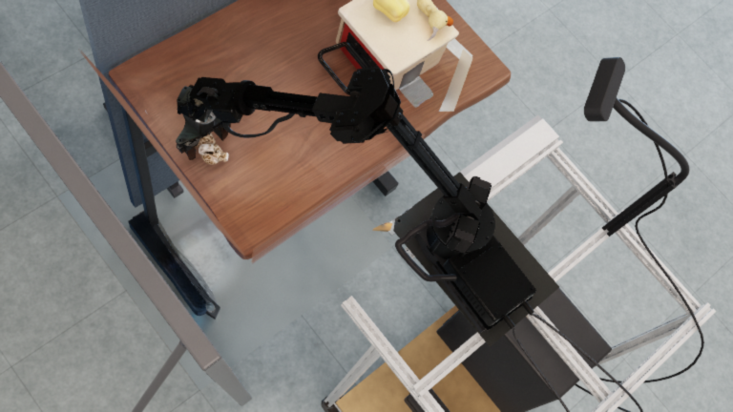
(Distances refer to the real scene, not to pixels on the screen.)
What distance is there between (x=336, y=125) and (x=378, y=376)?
907 mm

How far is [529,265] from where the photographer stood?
132.7 cm

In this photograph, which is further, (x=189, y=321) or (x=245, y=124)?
(x=245, y=124)

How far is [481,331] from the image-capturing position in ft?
4.137

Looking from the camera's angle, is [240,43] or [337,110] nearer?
[337,110]

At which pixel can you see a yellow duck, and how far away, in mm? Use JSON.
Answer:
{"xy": [436, 24], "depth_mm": 1335}

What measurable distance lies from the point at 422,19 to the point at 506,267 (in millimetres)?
447

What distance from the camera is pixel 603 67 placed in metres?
1.051

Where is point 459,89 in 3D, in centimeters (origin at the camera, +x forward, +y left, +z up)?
(144.5, -16.8, 21.1)

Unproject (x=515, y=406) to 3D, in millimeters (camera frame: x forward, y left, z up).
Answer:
(1709, -319, -429)

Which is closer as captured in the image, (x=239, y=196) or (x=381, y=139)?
(x=239, y=196)

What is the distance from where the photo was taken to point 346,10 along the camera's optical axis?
52.91 inches

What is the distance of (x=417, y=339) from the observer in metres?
1.828

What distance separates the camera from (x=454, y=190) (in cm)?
113.8

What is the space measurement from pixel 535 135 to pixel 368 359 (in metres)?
0.491

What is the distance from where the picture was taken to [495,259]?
1243 millimetres

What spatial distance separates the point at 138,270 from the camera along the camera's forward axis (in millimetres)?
1143

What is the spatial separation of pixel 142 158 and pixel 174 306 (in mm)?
579
